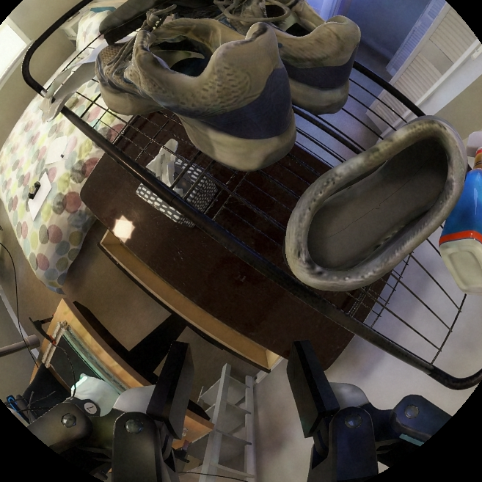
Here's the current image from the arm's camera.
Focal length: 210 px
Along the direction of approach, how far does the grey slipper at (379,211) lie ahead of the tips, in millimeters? Around 86 millimeters forward.
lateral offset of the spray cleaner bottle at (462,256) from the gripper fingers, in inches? It's 9.2 inches to the right.
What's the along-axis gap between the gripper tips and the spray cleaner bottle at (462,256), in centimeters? Estimated 4.1 centimeters.
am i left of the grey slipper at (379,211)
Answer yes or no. yes
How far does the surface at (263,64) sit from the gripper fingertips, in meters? It measures 0.141 meters.
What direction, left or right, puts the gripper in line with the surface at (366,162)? I'm going with right.
